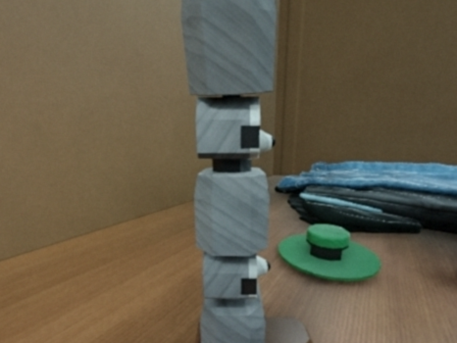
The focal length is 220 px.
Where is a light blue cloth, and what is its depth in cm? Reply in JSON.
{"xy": [358, 207], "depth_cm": 32.8}
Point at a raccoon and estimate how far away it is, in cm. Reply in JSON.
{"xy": [228, 291], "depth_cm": 8.3}
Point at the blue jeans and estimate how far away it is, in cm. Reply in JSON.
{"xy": [354, 178], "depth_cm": 41.2}
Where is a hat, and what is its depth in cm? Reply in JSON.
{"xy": [303, 251], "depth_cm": 22.9}
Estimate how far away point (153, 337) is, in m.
0.137
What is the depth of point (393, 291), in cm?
17.9
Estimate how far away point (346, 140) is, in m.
0.738
